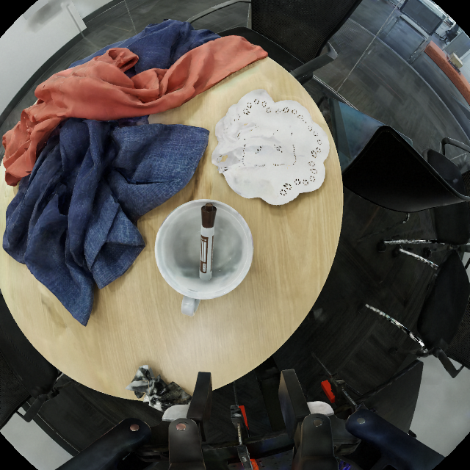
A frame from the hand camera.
In the plane perpendicular to the gripper's axis, the tool must move to align with the brown white marker at (206, 247) by 4 cm to the left and 6 cm up.
Along the camera's viewing axis, the brown white marker at (206, 247) is 27 cm out.
The gripper's vertical error to the dark blue cloth at (84, 183), expressed in its own frame, is 16 cm up.
